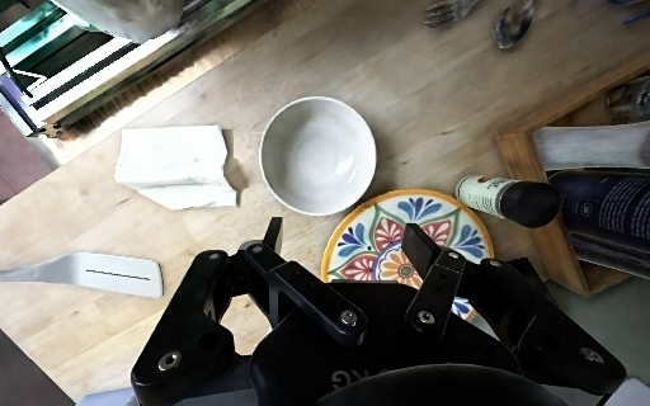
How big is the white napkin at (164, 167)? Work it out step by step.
Real size ≈ 13.9 cm
Edge pixels: (115, 170), (223, 165)
Apparent size = √((223 - 115)² + (170 - 165)²) = 108 px
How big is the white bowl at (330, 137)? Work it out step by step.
Real size ≈ 14.5 cm
Edge pixels: (318, 96), (318, 215)
Apparent size = 215 - 96 = 119 px
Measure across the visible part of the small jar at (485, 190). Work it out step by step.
Real size ≈ 4.6 cm
Edge pixels: (479, 210), (491, 176)
Apparent size = √((491 - 479)² + (210 - 176)²) = 36 px
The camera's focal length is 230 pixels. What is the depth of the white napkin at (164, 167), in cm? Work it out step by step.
Depth = focal length × real size / apparent size = 230 × 13.9 / 108 = 29.6 cm
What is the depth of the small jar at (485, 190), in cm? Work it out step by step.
Depth = focal length × real size / apparent size = 230 × 4.6 / 36 = 29.4 cm
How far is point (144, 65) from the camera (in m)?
0.329
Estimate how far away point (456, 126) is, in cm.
32.8
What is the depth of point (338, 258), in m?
0.348
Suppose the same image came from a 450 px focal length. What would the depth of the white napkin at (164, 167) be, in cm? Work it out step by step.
Depth = focal length × real size / apparent size = 450 × 13.9 / 108 = 57.9 cm
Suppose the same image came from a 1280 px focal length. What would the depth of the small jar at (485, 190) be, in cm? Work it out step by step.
Depth = focal length × real size / apparent size = 1280 × 4.6 / 36 = 163.6 cm
